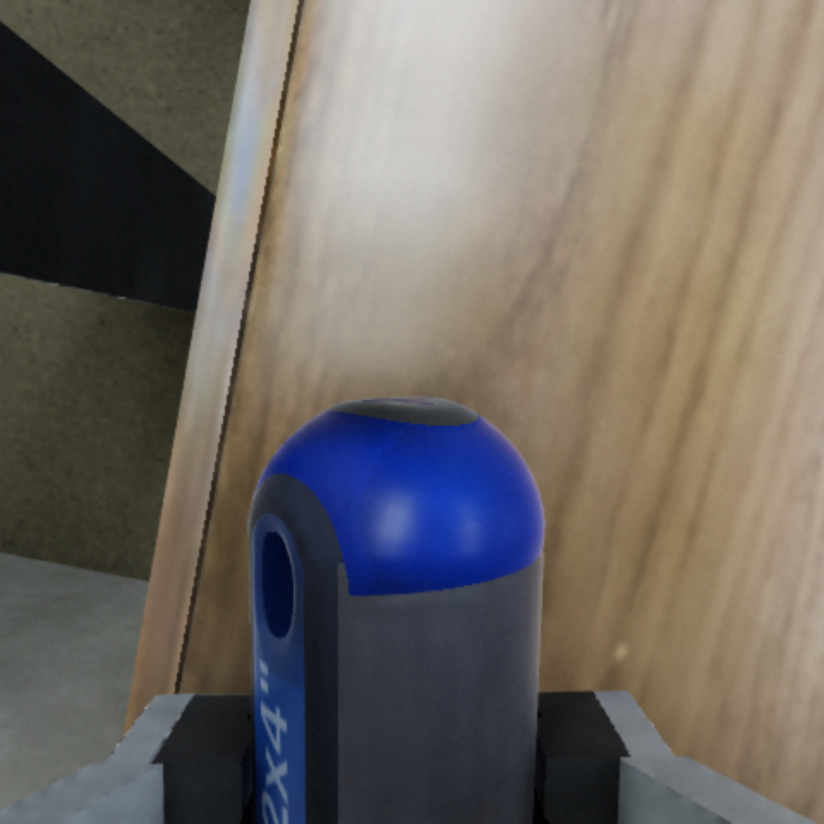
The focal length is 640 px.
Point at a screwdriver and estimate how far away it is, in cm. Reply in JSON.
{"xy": [352, 646], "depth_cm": 6.0}
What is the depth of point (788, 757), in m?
0.115
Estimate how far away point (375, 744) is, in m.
0.060
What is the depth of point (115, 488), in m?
0.982
